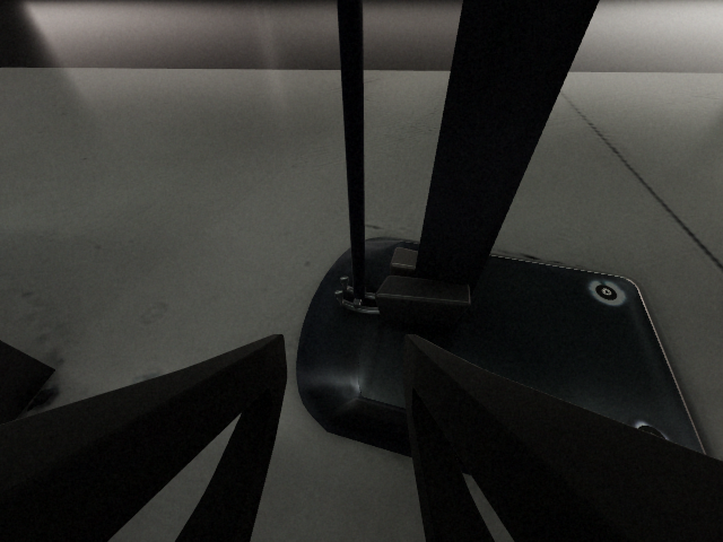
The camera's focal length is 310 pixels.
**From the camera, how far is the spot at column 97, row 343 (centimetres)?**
I'd say 22.6 centimetres.

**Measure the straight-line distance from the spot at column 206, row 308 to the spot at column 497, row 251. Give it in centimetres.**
Close to 25.6 centimetres.

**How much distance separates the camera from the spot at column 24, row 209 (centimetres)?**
That's 33.3 centimetres.

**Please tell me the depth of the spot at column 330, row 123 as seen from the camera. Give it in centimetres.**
About 45.9 centimetres.

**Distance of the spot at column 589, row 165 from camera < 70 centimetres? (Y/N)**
Y

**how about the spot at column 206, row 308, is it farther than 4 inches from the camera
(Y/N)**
Y

